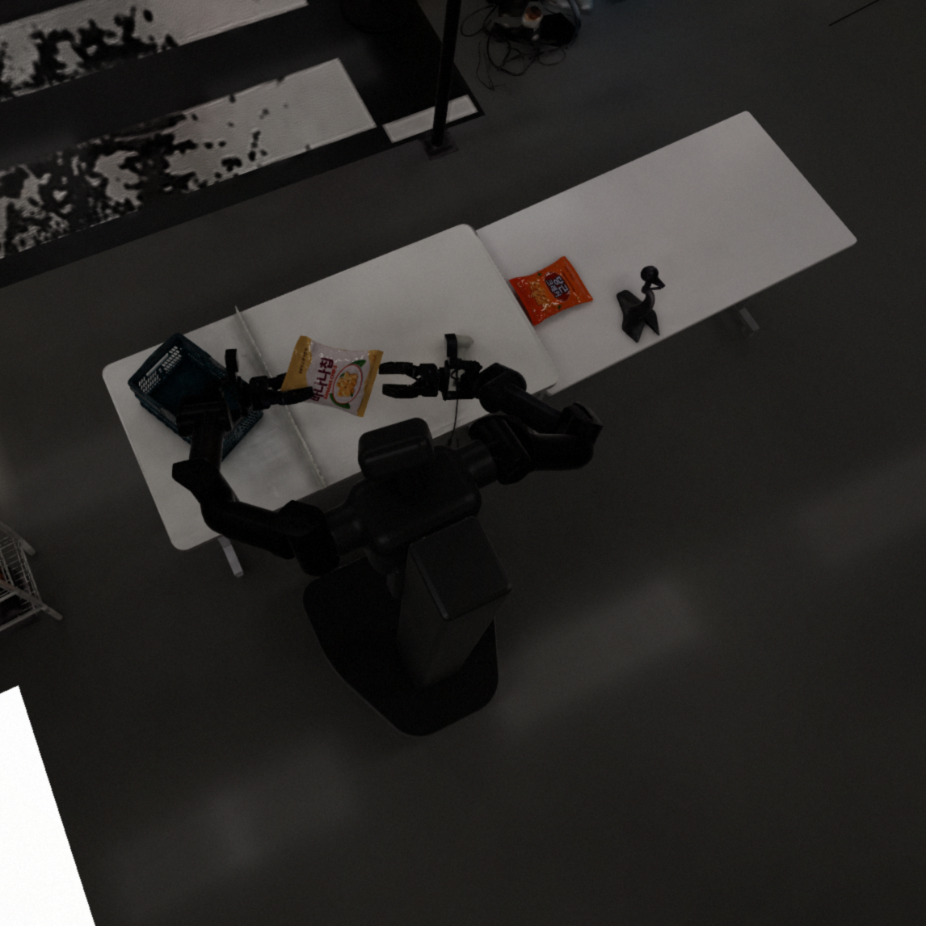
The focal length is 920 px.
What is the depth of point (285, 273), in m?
3.65
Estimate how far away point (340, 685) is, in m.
3.09
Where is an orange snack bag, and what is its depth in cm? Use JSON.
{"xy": [546, 283], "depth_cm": 281.7}
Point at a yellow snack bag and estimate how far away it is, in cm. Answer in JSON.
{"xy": [347, 368], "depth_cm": 231.2}
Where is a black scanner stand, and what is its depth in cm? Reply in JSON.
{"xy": [635, 316], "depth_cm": 280.5}
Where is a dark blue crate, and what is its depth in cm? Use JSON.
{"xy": [189, 377], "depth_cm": 264.9}
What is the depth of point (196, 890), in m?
2.84
